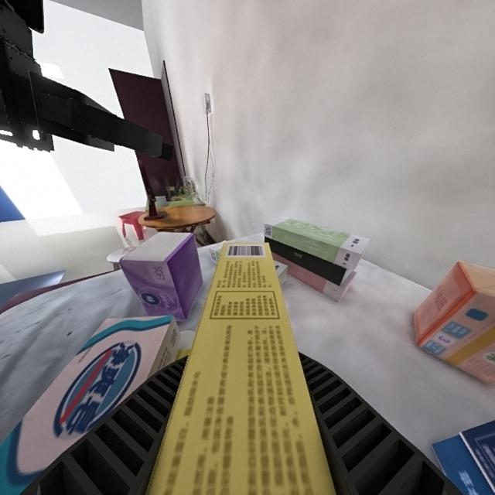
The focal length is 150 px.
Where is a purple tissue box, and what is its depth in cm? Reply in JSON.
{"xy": [161, 256], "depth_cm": 19.0}
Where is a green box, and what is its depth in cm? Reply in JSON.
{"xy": [336, 247], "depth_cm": 24.2}
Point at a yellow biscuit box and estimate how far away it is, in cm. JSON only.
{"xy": [250, 427], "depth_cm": 4.0}
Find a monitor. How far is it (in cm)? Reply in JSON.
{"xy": [151, 207], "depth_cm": 115.9}
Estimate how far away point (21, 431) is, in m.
0.08
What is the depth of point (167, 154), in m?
0.28
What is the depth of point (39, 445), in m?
0.07
